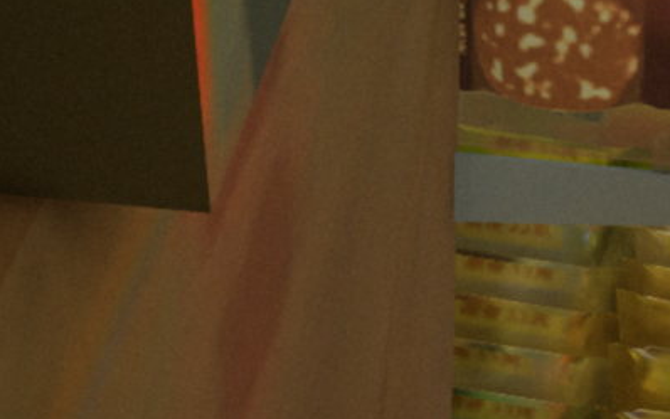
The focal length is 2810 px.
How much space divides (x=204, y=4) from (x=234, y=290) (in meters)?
0.212

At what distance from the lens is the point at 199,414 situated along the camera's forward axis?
733 millimetres

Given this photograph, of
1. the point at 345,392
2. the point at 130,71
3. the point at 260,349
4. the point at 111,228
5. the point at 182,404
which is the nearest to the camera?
the point at 130,71

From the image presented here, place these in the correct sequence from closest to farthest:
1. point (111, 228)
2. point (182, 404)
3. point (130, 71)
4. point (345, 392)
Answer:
1. point (130, 71)
2. point (111, 228)
3. point (182, 404)
4. point (345, 392)

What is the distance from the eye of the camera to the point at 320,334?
33.62 inches

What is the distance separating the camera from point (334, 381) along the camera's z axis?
881 mm

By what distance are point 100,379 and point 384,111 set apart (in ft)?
0.893

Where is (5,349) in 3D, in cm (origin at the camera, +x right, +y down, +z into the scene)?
(-6.6, 2.8, 56.4)

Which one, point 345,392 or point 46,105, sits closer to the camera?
point 46,105

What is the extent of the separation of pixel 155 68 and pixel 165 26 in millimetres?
11

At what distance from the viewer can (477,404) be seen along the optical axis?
116.1 cm

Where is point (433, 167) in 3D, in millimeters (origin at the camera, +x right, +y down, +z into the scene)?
(34, -15, 980)

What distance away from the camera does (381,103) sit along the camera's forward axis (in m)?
0.885

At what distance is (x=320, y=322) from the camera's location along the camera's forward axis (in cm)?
85.2

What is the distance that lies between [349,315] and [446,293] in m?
0.163

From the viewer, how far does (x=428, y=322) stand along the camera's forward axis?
1.015 metres

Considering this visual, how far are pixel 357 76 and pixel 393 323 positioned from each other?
5.15 inches

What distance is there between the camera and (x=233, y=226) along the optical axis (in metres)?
0.738

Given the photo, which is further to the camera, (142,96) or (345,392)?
(345,392)

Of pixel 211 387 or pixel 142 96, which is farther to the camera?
pixel 211 387

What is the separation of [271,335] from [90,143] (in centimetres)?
24.0

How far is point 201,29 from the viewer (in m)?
0.546

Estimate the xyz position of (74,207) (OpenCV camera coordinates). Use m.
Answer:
(-0.055, 0.000, 0.599)
